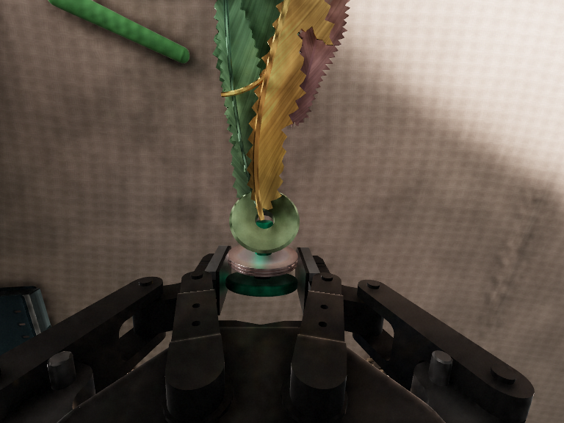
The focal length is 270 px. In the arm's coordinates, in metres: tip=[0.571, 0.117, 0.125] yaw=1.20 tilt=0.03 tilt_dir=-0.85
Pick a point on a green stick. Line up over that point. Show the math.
Green stick: at (113, 20)
Where the gripper would land: (266, 227)
Error right in the picture ~ -0.104 m
Error up in the picture ~ 0.142 m
Picture right, in the arm's axes = (cos(yaw), sin(yaw)) = (cos(1.20), sin(1.20)) = (0.362, 0.932)
Picture up, in the arm's axes = (-sin(yaw), cos(yaw)) = (-0.932, 0.362)
Move = error right * picture right + error up * picture up = -0.104 * (0.362, 0.932) + 0.142 * (-0.932, 0.362) = (-0.170, -0.046) m
Goal = tip + move = (0.571, 0.117) + (-0.170, -0.046) = (0.401, 0.071) m
Distance to move = sqrt((-0.170)**2 + (-0.046)**2) = 0.176 m
Lined up to begin with (within 0.02 m)? 0.176 >= 0.02, so no
